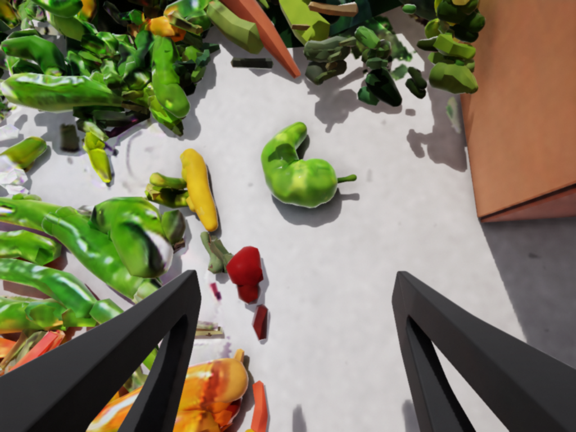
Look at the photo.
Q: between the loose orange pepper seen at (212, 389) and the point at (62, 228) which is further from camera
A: the point at (62, 228)
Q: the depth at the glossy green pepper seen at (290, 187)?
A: approximately 8.3in
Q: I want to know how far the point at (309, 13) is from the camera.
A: approximately 8.6in
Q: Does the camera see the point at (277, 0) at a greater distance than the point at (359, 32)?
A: yep
